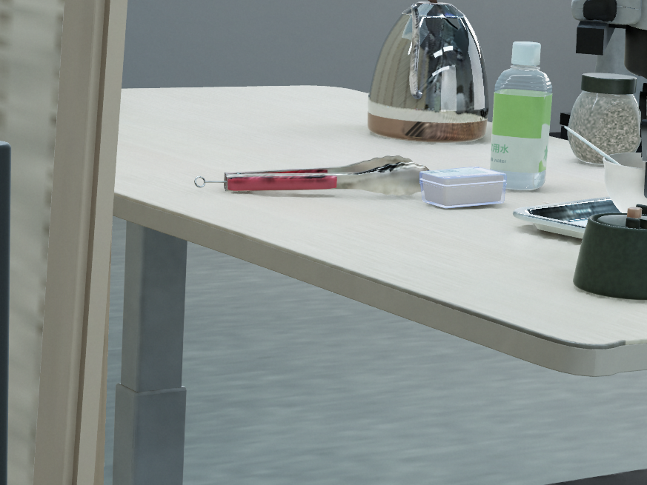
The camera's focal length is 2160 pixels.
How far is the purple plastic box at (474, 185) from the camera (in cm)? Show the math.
True size ≈ 8.9 cm
Endpoints: (421, 190), (506, 183)
Size in the image = √((506 − 421)² + (190 − 183)²) = 85 px
Depth = focal length × true size / size in the image = 2160 × 8.9 / 85 = 226.2 cm
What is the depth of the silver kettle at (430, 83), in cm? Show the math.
True size ≈ 15.4 cm
Endpoints: (423, 142), (438, 17)
Size in the image = √((438 − 423)² + (142 − 17)²) = 126 px
Depth = focal length × true size / size in the image = 2160 × 15.4 / 126 = 264.0 cm
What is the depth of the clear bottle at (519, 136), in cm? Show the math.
True size ≈ 13.4 cm
Endpoints: (516, 190), (525, 65)
Size in the image = √((525 − 516)² + (190 − 65)²) = 125 px
Depth = focal length × true size / size in the image = 2160 × 13.4 / 125 = 231.6 cm
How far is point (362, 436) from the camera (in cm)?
398.7
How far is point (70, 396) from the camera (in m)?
1.126
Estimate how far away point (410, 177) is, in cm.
224.1
